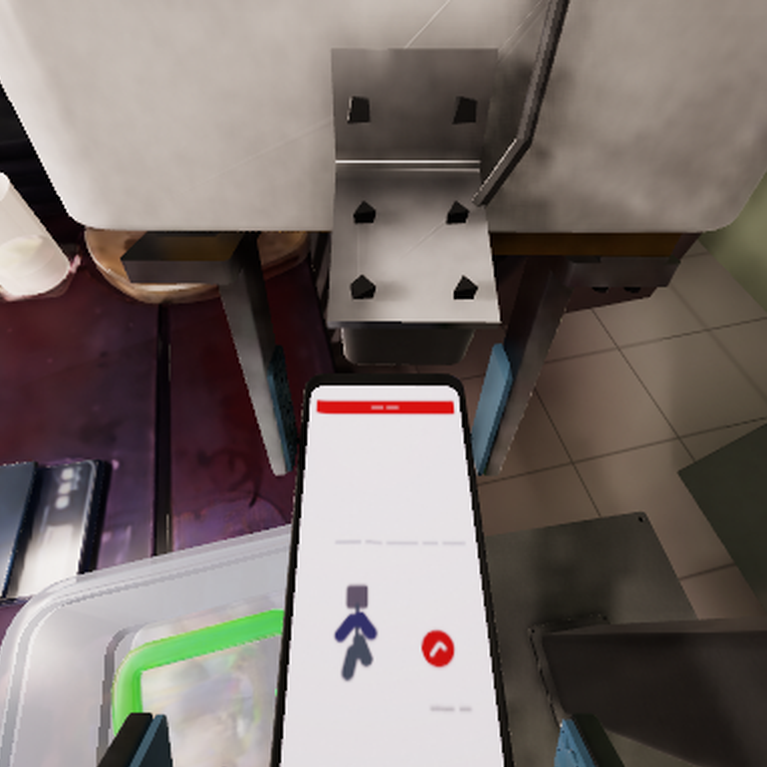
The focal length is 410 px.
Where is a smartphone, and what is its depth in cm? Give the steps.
Location: (402, 581)
Opposite edges: (285, 588), (489, 588)
Apparent size = 489 − 285 = 204 px
True size ≈ 7.4 cm
Depth = focal length × true size / apparent size = 410 × 7.4 / 204 = 14.9 cm
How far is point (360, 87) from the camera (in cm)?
6.9
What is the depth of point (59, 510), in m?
0.396
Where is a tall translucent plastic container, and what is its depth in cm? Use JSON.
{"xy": [27, 270], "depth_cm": 52.5}
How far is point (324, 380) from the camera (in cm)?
19.1
